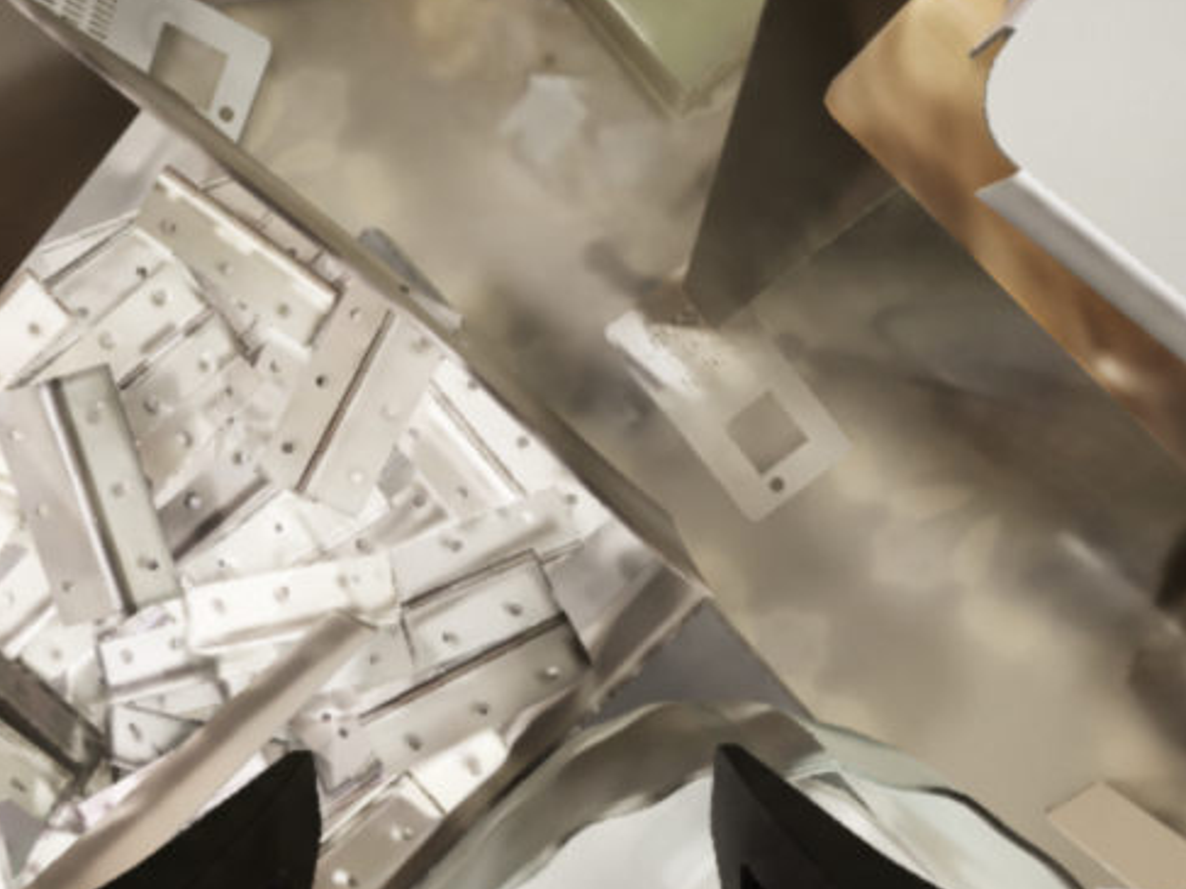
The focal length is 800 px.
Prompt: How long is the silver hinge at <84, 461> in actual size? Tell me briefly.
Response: About 7.1 cm, I think.

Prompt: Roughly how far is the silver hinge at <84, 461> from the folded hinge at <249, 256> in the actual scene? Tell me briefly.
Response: ~8.0 cm

